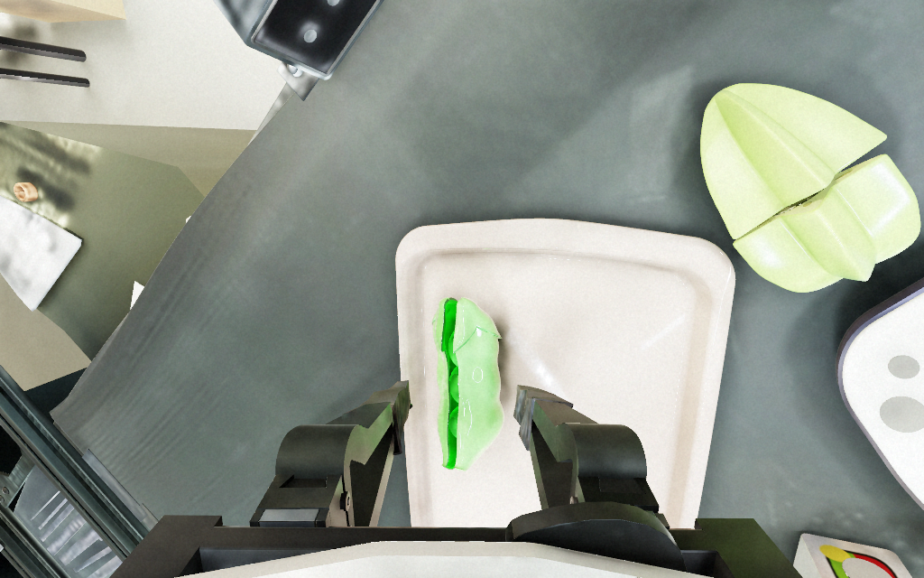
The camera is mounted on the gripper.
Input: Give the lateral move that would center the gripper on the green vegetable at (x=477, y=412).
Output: 8 millimeters to the right.
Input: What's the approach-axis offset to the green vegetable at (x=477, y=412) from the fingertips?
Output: 10 millimeters.
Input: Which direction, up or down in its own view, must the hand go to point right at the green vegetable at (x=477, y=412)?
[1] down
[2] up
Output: 1
